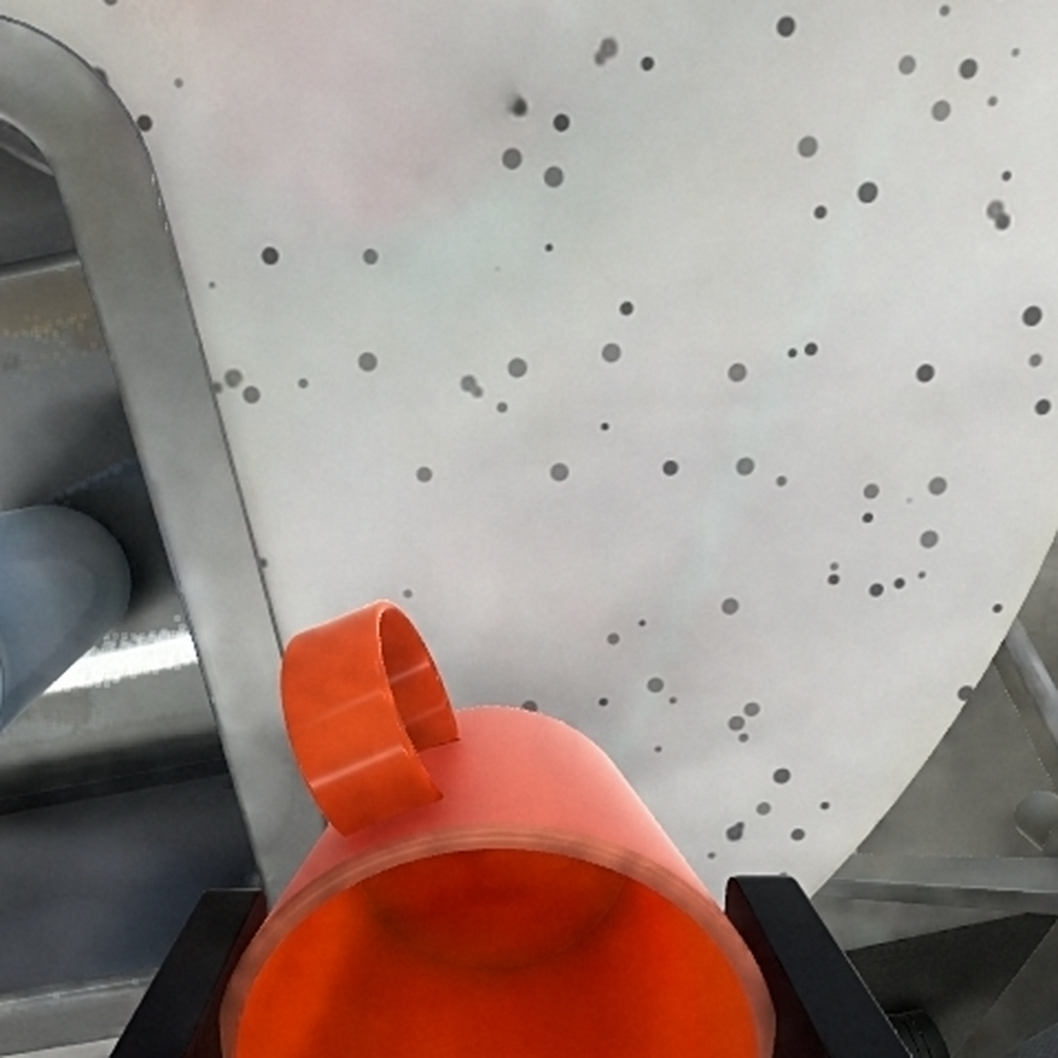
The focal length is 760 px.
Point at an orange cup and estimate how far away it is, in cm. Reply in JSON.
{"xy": [618, 1052], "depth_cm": 10.0}
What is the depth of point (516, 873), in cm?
11.6
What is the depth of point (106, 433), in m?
0.196
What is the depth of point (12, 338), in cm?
19.1
